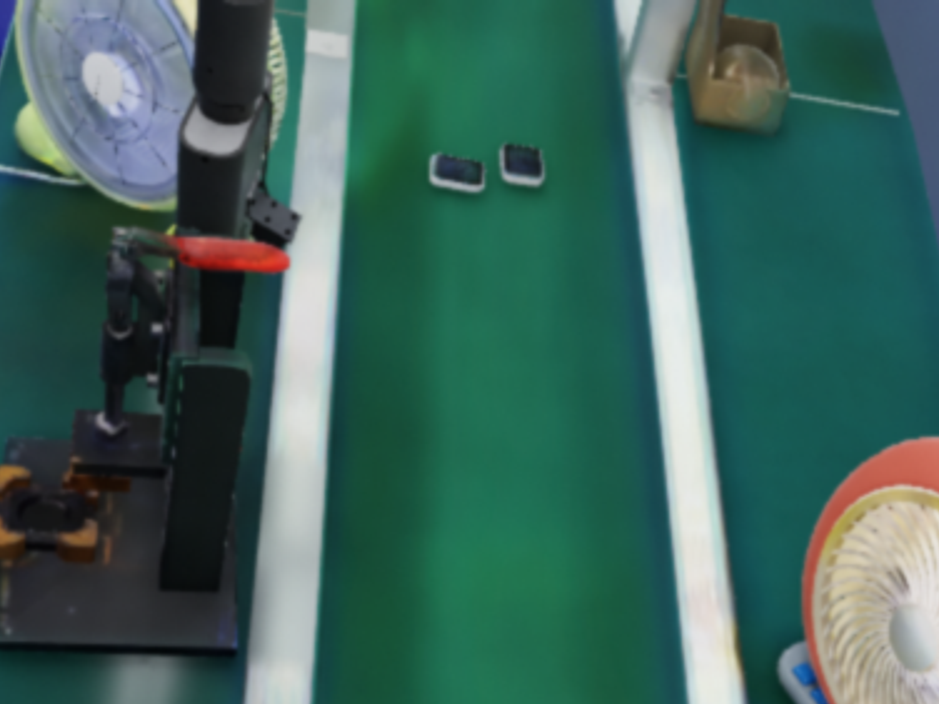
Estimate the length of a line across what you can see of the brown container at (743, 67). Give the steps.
True size ≈ 10.4 cm
Edge pixels: (684, 58), (786, 75)
Size in the image = √((786 - 684)² + (75 - 58)²) = 103 px
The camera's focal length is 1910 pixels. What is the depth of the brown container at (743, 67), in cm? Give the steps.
Distance = focal length · true size / size in the image = 1910 · 10.4 / 103 = 192.9 cm
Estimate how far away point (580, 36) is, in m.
1.873
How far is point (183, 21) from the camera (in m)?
1.378
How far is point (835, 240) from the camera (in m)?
1.741
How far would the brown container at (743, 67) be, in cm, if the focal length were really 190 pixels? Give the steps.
Distance = focal length · true size / size in the image = 190 · 10.4 / 103 = 19.2 cm
